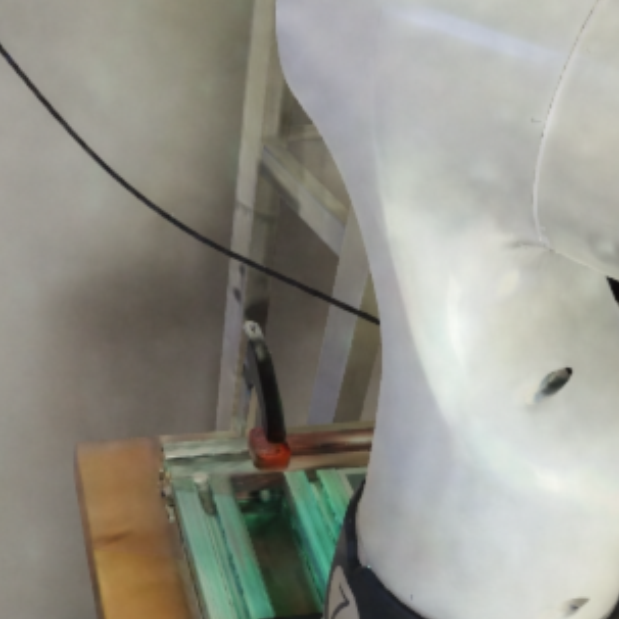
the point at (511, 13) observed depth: 11.8 inches
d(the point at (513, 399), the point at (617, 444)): 1.5 inches
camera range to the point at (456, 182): 12.8 inches
